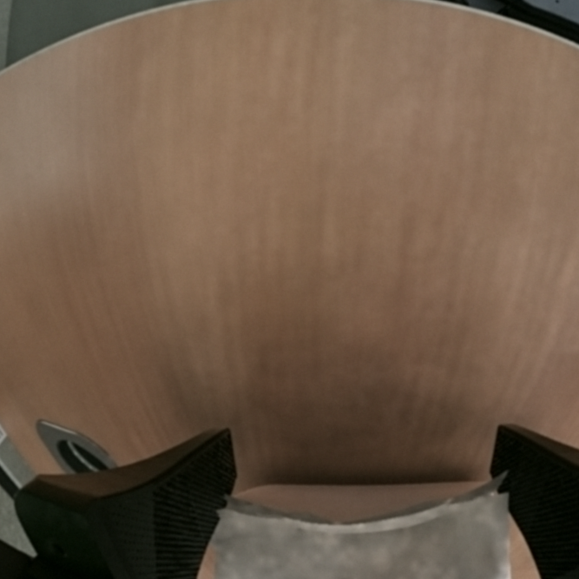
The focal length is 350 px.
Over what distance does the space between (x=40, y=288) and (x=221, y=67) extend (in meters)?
0.114

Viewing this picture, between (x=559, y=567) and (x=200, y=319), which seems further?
(x=200, y=319)

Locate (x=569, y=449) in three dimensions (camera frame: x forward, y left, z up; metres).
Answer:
(0.063, -0.073, -0.041)

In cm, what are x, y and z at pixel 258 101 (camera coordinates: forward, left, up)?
(8.1, 0.9, 4.8)

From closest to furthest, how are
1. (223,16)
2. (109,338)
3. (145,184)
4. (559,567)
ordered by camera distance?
(559,567) < (223,16) < (145,184) < (109,338)

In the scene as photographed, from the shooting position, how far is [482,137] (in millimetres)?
72

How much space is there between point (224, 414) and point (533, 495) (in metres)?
0.113

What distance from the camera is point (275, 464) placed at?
13.9 cm

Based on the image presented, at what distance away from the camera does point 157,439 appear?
0.492 feet

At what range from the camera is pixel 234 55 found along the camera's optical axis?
0.250 feet

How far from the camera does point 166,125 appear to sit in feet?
0.287

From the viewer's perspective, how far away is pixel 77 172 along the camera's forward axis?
9.9 cm

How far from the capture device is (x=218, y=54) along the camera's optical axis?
0.077 m

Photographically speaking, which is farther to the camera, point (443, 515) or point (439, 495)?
point (439, 495)

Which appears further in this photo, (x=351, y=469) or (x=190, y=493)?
(x=351, y=469)

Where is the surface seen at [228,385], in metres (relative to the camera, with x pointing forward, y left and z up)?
(0.123, 0.023, -0.035)

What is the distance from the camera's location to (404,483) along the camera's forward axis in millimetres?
130

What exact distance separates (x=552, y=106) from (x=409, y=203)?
0.159 feet

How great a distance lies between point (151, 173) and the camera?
0.310ft

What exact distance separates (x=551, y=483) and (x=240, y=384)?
0.105 meters

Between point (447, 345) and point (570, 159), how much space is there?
2.63 inches

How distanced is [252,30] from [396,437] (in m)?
0.140

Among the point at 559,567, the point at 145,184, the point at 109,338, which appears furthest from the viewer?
the point at 109,338
